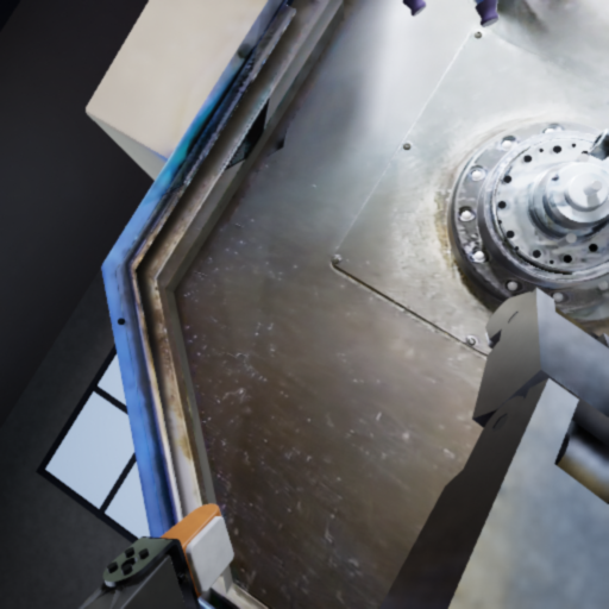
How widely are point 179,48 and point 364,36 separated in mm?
240

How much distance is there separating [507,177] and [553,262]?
0.294 feet

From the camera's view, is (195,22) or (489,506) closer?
(489,506)

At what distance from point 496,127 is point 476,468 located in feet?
1.54

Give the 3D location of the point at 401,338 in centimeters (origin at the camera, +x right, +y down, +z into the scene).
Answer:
(10.2, 3.6, 45.3)

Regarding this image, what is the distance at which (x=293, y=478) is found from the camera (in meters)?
0.45

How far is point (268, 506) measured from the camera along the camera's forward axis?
45.1cm

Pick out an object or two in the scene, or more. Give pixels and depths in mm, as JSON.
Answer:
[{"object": "sliding door", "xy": [158, 194], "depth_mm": 450}]

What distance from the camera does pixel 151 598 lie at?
0.16 meters

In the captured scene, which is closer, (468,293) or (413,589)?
(413,589)

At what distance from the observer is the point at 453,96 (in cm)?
46.9

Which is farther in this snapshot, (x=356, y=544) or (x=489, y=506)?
(x=356, y=544)

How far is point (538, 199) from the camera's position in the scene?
0.39 meters

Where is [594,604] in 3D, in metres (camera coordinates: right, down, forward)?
(0.044, 0.045, 0.065)

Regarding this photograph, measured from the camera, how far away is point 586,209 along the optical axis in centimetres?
36.4

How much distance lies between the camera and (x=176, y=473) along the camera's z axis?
44.1 cm

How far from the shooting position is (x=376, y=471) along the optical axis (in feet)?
1.45

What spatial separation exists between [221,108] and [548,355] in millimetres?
440
